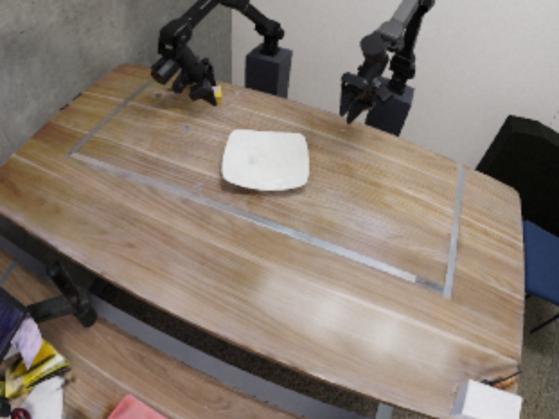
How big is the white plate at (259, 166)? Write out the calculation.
Physical size: about 21.2 cm
Edge pixels: (222, 160), (308, 160)
Size in pixels = 308 - 222 = 86 px
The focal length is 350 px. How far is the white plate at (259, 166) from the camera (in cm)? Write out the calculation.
Distance = focal length * physical size / size in pixels = 350 * 21.2 / 86 = 86.3 cm
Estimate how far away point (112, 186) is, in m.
0.774
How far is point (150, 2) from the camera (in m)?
1.077
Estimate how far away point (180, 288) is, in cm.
65.0
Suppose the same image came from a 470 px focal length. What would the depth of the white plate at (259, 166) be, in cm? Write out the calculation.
Distance = focal length * physical size / size in pixels = 470 * 21.2 / 86 = 115.9 cm
